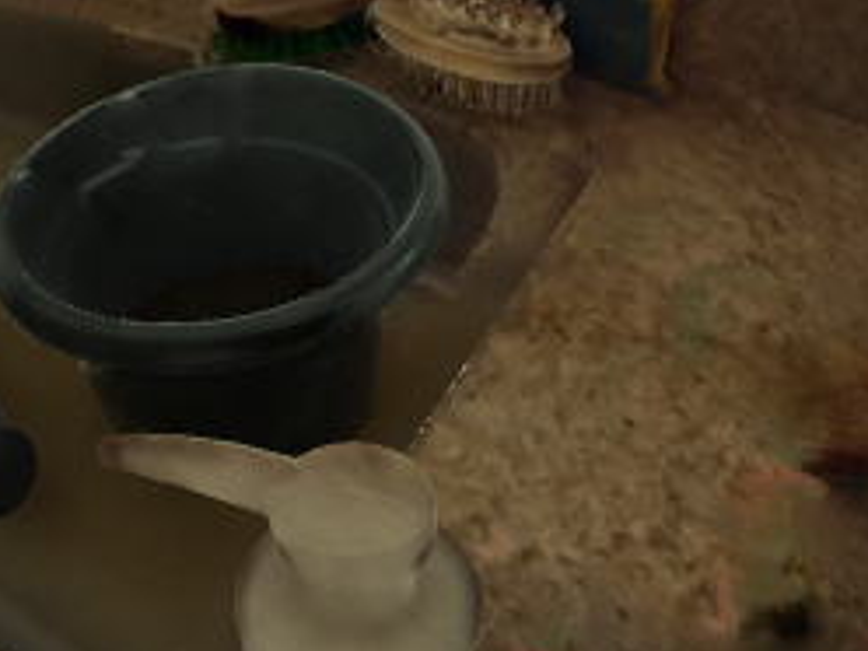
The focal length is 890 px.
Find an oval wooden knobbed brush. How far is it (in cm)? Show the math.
Position in the image: (460, 47)
Opposite edges: (374, 23), (573, 56)
Apparent size = √((573 - 374)² + (56 - 23)²) = 202 px
True size ≈ 10.8 cm
Distance from the camera = focal length × true size / apparent size = 890 × 10.8 / 202 = 47.6 cm
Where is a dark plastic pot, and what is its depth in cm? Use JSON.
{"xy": [201, 183], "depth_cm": 47.1}
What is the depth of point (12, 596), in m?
0.365
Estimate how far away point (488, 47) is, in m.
0.437
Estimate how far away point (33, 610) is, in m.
0.360
